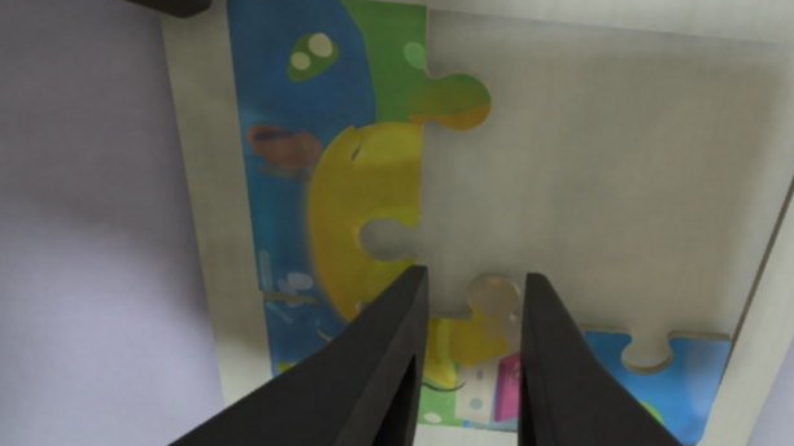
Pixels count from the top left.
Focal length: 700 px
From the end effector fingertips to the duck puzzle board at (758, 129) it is 5.3 centimetres.
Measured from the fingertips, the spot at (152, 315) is 7.0 centimetres away.
